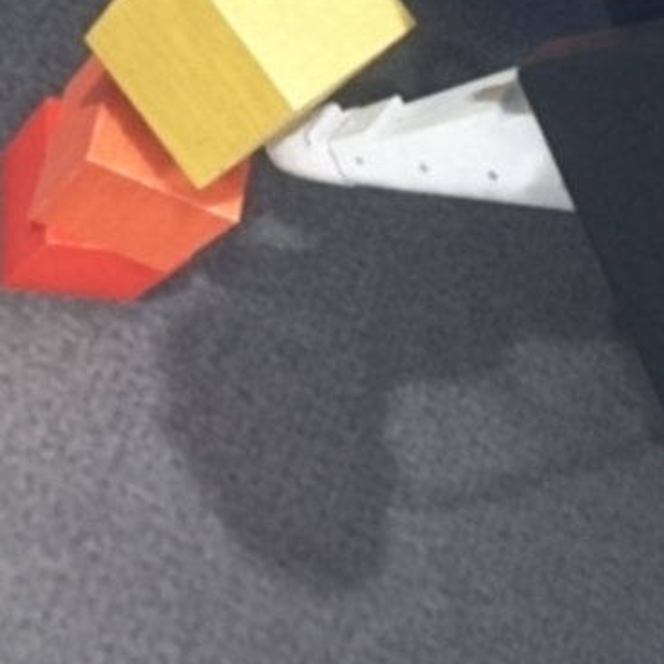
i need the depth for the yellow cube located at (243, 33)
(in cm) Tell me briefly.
Approximately 15.3 cm.
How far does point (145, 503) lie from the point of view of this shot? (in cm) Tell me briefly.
Somewhere near 24.0 cm.
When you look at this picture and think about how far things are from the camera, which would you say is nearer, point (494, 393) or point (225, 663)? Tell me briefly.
It's point (225, 663).
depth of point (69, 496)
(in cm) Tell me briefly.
About 23.1 cm from the camera.
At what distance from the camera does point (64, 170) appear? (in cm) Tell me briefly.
It's roughly 19.5 cm from the lens.
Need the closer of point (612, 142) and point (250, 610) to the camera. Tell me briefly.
Closer: point (612, 142)
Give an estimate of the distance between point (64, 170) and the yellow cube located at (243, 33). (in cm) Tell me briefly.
5.6 cm or so.
